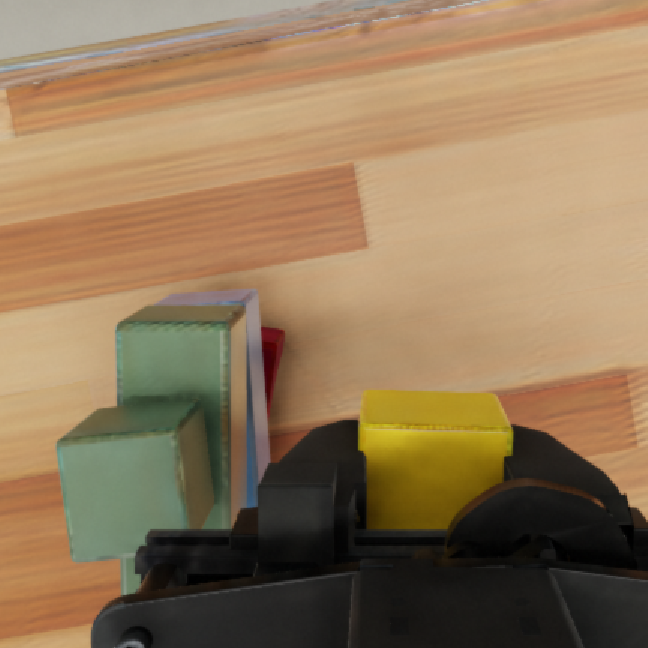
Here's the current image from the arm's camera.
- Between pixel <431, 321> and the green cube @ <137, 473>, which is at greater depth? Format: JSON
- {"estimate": "pixel <431, 321>"}
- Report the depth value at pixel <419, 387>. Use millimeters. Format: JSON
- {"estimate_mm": 324}
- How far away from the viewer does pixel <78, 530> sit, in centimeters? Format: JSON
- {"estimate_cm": 21.4}
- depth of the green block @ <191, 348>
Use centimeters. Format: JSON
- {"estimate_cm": 23.5}
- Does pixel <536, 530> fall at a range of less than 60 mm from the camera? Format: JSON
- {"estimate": false}
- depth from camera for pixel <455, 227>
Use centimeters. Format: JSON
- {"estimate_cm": 31.3}
